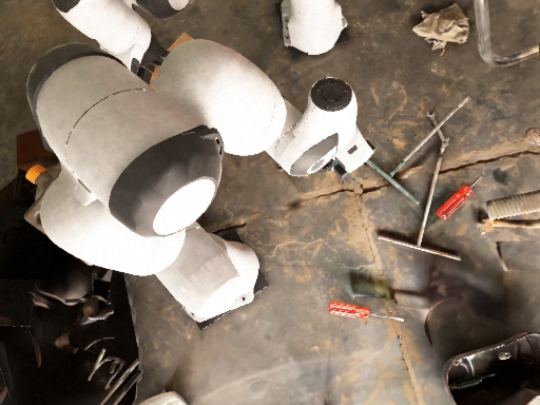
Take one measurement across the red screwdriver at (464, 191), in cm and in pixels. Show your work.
Actual size: about 15.0 cm
Edges: (439, 217), (483, 174)
Apparent size = sqrt((483 - 439)^2 + (217 - 174)^2) = 62 px
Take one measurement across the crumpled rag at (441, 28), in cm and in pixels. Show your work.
Actual size: about 9.1 cm
Edges: (437, 12), (445, 45)
Apparent size = sqrt((445 - 437)^2 + (45 - 12)^2) = 34 px
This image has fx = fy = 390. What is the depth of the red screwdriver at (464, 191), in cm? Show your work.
Distance from the camera = focal length * actual size / apparent size = 390 * 15.0 / 62 = 94.4 cm
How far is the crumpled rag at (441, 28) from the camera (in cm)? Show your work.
Distance from the camera = focal length * actual size / apparent size = 390 * 9.1 / 34 = 104.4 cm
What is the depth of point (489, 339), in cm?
85.3
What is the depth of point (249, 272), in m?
0.92
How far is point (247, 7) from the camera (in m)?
1.20
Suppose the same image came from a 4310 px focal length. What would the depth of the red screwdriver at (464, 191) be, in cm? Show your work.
Distance from the camera = focal length * actual size / apparent size = 4310 * 15.0 / 62 = 1042.7 cm
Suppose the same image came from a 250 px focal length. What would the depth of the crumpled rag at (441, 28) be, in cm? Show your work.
Distance from the camera = focal length * actual size / apparent size = 250 * 9.1 / 34 = 66.9 cm
